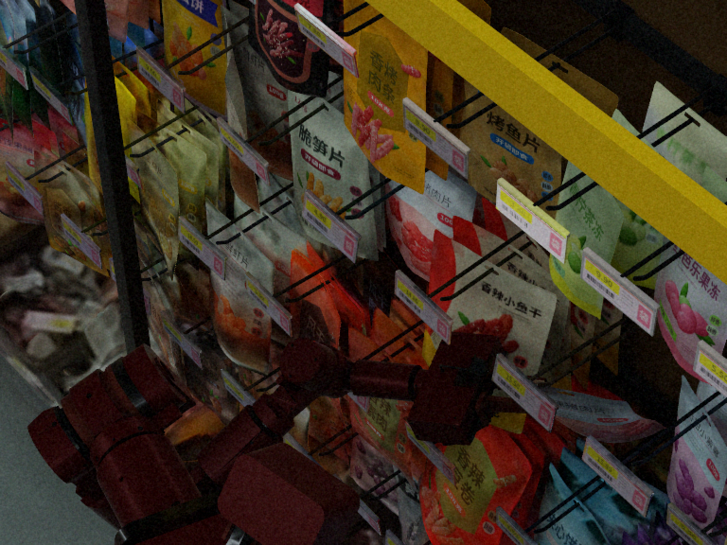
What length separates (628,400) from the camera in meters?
2.87

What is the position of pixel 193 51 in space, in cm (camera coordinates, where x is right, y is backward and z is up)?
(-22.8, -277.5, 29.7)

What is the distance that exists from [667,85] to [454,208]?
386 millimetres

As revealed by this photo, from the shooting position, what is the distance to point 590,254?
84.13 inches

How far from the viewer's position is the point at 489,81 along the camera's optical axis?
2.01 m

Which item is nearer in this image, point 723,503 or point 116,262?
point 723,503

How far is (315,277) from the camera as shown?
2943 millimetres

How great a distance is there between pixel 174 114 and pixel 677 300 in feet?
3.64

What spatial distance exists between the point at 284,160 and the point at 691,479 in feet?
2.73

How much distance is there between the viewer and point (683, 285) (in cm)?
225.2

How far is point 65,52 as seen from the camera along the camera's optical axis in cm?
332.9

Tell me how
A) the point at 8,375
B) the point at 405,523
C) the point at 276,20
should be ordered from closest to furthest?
1. the point at 276,20
2. the point at 405,523
3. the point at 8,375

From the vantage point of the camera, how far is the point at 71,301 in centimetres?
381.9

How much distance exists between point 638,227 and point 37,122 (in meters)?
1.51

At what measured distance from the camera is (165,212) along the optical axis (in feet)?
10.37

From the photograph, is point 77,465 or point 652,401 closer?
point 77,465

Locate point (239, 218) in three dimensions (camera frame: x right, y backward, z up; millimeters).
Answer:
(-178, -2977, 79)
